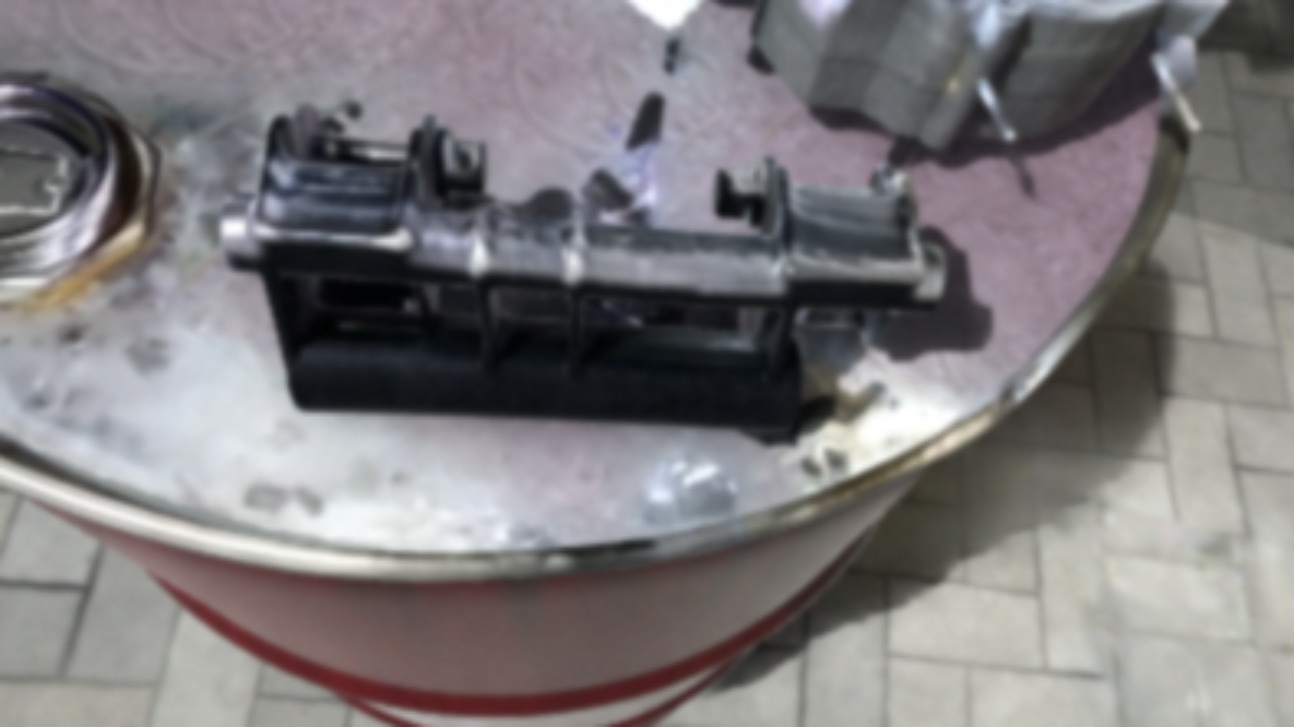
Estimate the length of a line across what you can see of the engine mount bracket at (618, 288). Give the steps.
True size ≈ 18.4 cm
Opposite edges: (219, 248), (896, 317)
Apparent size = sqrt((896 - 219)^2 + (317 - 248)^2) = 681 px
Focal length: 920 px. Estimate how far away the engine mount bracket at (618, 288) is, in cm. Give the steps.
Distance = focal length * true size / apparent size = 920 * 18.4 / 681 = 24.9 cm
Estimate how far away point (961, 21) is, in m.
0.292
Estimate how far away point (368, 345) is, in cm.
25.9
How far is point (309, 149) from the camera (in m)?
0.256
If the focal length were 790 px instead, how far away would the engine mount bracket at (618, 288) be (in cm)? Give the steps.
Distance = focal length * true size / apparent size = 790 * 18.4 / 681 = 21.3 cm
